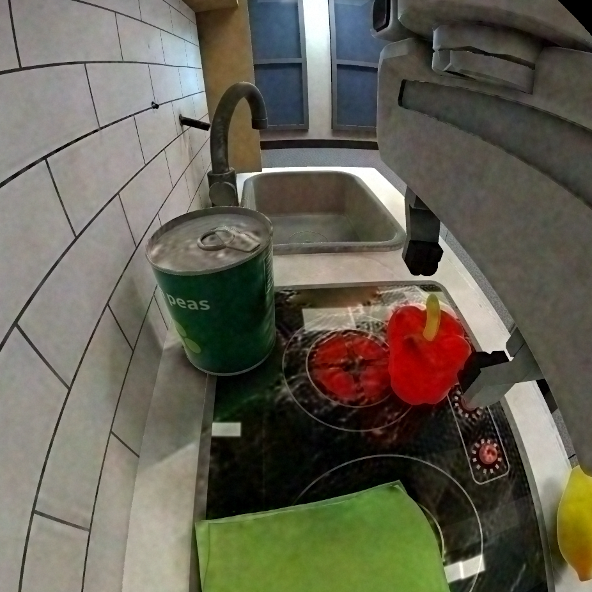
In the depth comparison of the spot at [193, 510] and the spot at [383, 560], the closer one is the spot at [383, 560].
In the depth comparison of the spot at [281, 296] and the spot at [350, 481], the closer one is the spot at [350, 481].
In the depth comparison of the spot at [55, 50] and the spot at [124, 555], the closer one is the spot at [55, 50].
